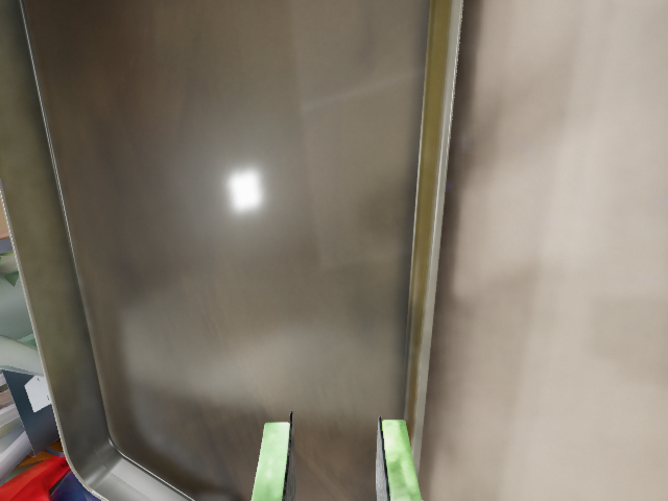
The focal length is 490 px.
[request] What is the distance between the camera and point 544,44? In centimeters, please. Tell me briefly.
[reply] Close to 15.0 centimetres.
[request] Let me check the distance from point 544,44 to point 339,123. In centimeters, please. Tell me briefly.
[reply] About 7.6 centimetres.
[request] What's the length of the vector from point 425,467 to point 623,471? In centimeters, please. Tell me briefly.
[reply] ~8.3 centimetres
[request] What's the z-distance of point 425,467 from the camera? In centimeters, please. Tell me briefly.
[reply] I'd say 22.8 centimetres.
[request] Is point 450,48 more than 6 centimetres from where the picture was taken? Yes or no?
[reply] yes
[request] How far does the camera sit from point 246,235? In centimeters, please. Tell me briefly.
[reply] Estimated at 23.9 centimetres.
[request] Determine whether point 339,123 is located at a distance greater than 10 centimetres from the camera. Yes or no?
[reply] yes
